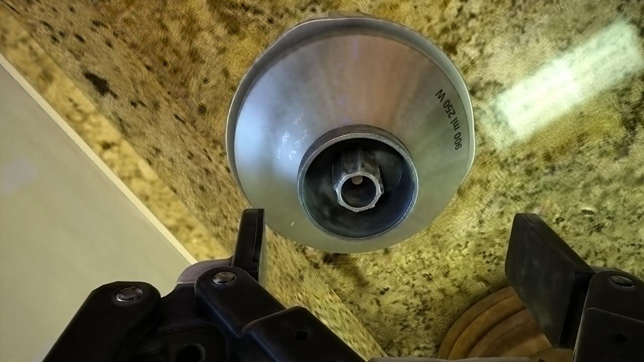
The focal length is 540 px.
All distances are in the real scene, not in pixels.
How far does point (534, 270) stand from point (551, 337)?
1.9cm

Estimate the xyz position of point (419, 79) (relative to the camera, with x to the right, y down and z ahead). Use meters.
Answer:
(0.047, -0.049, 0.262)

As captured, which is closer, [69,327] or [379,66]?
[69,327]

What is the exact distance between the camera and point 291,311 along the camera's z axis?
9.5 cm

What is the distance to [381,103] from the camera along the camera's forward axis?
0.823 ft

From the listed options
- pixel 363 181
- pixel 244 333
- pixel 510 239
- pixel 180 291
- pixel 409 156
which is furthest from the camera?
pixel 363 181

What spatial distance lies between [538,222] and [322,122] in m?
0.12

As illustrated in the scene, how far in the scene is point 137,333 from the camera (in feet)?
0.33

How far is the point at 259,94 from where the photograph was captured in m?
0.27

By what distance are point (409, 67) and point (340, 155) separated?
2.14 inches

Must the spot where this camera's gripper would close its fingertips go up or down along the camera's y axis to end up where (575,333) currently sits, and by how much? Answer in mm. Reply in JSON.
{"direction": "down", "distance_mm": 21}

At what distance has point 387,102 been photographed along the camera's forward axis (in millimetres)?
252

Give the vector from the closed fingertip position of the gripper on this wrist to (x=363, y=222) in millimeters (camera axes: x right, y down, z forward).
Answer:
(1, 6, 100)

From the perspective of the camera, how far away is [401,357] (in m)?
0.10

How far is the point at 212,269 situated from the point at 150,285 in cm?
1.3

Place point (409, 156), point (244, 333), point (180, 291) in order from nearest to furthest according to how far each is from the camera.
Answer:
point (244, 333) → point (180, 291) → point (409, 156)

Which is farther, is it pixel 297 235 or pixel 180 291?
pixel 297 235

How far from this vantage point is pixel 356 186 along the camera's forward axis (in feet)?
0.89

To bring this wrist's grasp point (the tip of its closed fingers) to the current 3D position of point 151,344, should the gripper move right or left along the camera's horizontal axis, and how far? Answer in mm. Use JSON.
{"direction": "left", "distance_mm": 54}

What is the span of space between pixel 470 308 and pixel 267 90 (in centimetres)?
30.8

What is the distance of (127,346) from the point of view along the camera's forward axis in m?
0.10

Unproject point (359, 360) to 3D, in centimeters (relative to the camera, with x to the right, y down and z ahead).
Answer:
(0.6, 2.8, 8.4)

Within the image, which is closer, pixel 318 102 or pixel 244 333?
pixel 244 333

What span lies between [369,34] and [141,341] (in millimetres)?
196

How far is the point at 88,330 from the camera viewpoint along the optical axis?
0.10 meters

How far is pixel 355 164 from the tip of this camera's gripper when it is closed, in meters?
0.08

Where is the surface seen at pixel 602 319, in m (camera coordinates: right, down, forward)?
(0.050, 0.025, 0.097)
